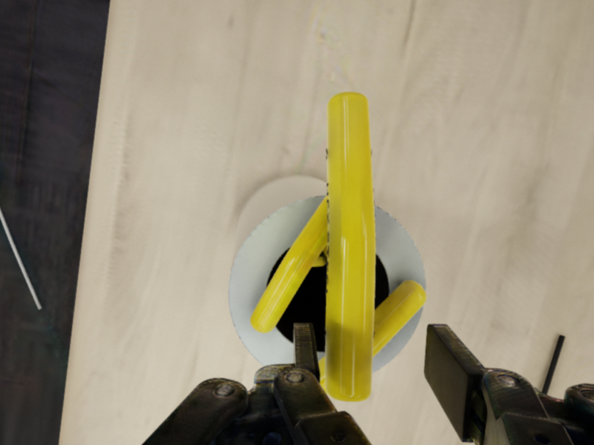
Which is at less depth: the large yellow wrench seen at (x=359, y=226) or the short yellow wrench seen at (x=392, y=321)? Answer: The large yellow wrench.
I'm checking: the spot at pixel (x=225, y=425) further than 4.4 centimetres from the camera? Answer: Yes.
